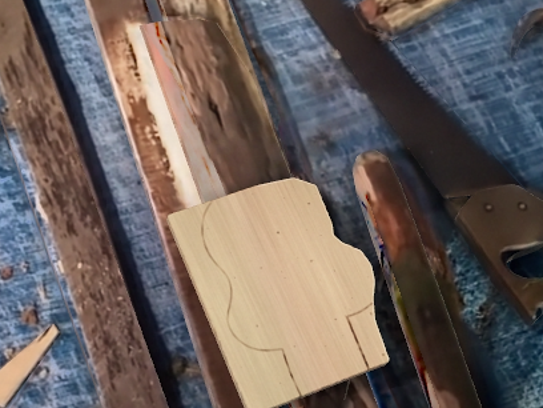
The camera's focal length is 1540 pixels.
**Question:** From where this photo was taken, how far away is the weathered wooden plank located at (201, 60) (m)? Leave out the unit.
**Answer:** 1.37

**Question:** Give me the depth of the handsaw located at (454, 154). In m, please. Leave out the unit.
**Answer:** 1.41

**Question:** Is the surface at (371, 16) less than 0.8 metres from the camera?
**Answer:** No.

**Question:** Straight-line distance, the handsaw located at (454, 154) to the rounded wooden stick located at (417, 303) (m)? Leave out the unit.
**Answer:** 0.17

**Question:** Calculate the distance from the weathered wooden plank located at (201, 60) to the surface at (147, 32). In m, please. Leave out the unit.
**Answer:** 0.06

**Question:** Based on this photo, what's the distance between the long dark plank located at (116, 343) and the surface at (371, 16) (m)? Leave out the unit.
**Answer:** 0.40

